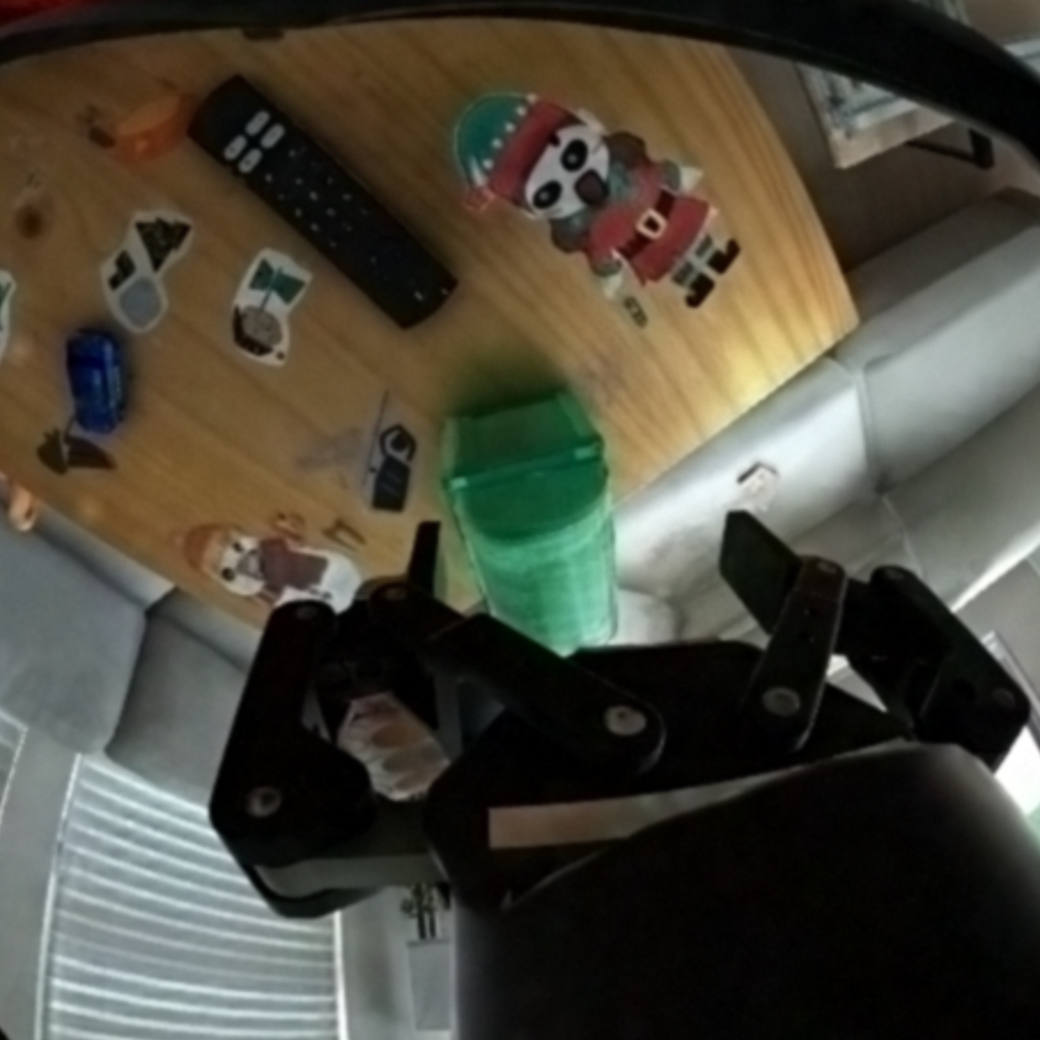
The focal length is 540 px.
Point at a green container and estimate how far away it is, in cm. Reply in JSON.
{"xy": [563, 572], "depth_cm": 26.1}
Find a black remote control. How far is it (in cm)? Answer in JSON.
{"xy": [343, 235], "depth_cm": 21.8}
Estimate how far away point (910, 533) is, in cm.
111.0
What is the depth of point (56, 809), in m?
0.808
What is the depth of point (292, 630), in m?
0.098
